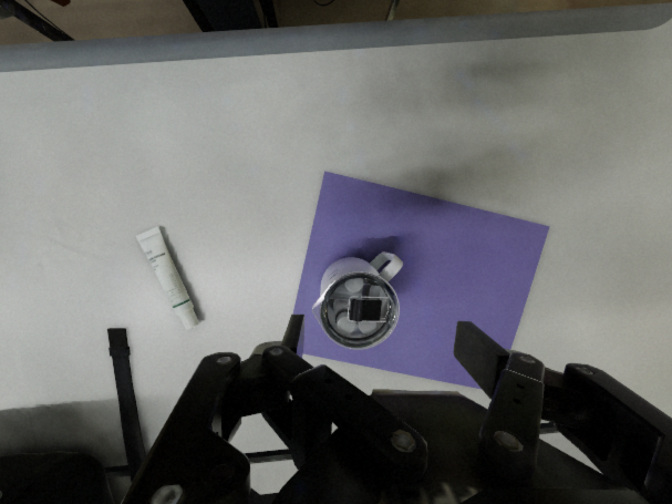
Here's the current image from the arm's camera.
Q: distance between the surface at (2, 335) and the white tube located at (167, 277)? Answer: 26.1 cm
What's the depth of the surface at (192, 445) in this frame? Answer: 6.5 cm
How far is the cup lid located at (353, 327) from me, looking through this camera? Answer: 30.0 cm
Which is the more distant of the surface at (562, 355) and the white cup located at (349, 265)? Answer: the surface at (562, 355)
